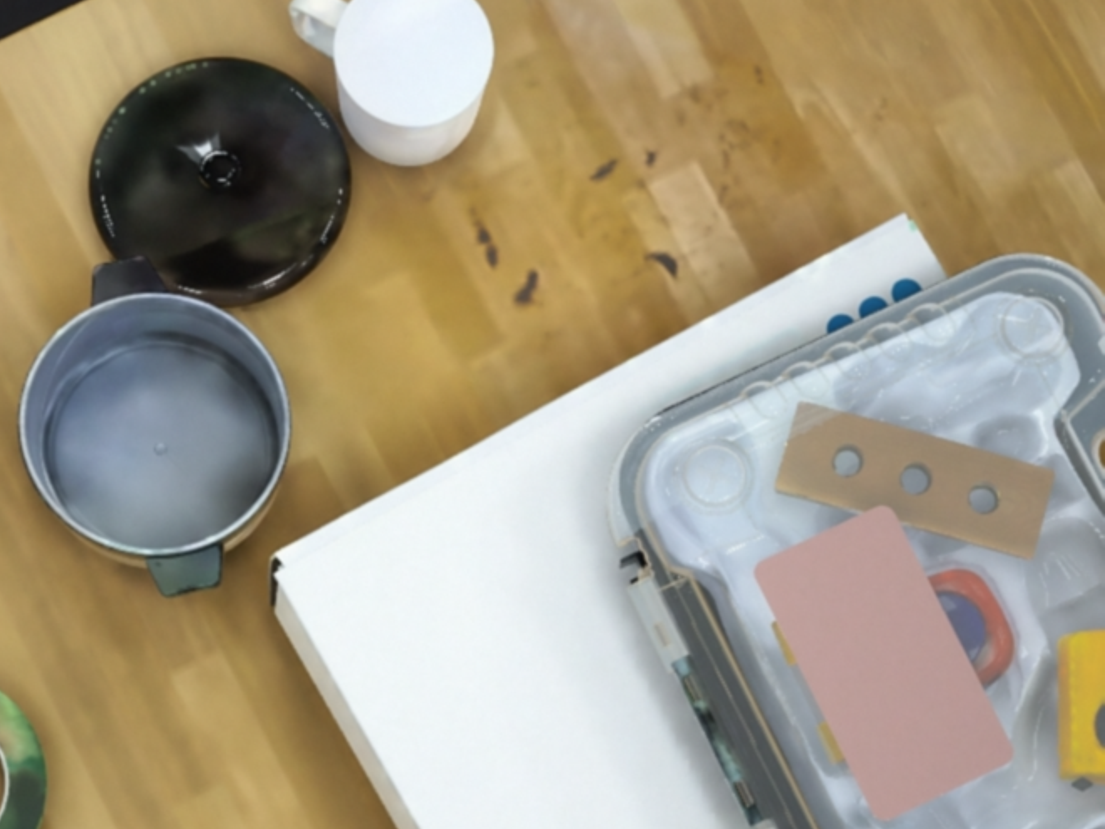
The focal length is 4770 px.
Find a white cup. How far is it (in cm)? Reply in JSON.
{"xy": [436, 42], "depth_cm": 217.9}
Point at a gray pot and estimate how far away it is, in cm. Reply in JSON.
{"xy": [131, 422], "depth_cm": 222.7}
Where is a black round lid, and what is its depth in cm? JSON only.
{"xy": [216, 168], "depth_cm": 222.6}
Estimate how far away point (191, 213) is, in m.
2.23
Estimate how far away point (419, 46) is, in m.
2.18
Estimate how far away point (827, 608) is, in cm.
201.7
